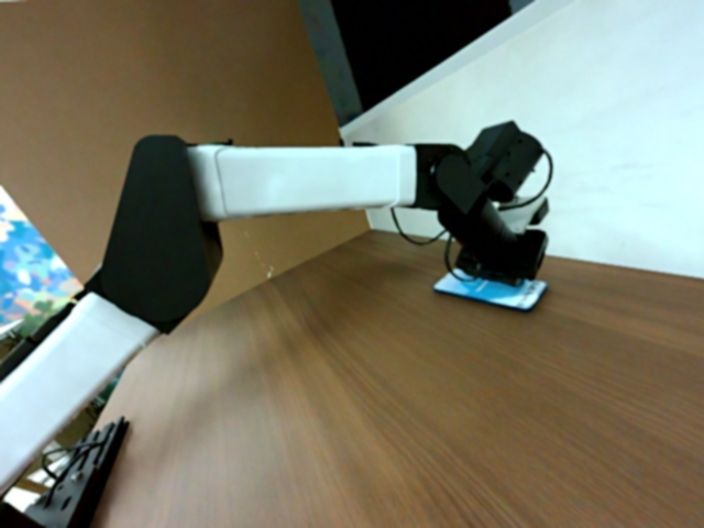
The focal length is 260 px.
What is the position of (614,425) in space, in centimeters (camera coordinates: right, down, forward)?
(22.0, 13.5, 22.2)

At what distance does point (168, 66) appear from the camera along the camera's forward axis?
0.663 m

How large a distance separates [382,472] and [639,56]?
20.23 inches

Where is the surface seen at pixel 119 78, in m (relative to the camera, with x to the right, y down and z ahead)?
(-0.547, -0.436, 0.622)

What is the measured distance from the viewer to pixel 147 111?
65.5 cm

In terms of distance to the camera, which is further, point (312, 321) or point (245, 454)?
point (312, 321)

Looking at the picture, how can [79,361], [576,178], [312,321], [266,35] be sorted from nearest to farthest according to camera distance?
[79,361] → [576,178] → [312,321] → [266,35]

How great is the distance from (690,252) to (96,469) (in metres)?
0.788

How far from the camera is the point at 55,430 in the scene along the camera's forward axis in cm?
20.6

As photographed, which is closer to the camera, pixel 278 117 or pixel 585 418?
pixel 585 418

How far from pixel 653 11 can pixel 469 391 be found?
438mm

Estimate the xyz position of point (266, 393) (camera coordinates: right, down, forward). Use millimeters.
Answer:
(-126, 192, 392)

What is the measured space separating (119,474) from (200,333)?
334 mm

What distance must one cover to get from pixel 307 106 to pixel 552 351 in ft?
2.861

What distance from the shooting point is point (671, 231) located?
1.081ft

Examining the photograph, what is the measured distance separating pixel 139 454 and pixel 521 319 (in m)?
0.558

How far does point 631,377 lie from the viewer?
25.0 centimetres

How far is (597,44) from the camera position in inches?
12.33

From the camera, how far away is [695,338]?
263 mm

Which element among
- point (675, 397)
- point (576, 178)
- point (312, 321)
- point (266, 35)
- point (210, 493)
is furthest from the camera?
point (266, 35)

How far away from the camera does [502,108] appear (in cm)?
43.3

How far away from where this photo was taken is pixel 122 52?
61.9 centimetres

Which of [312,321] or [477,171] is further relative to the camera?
[312,321]
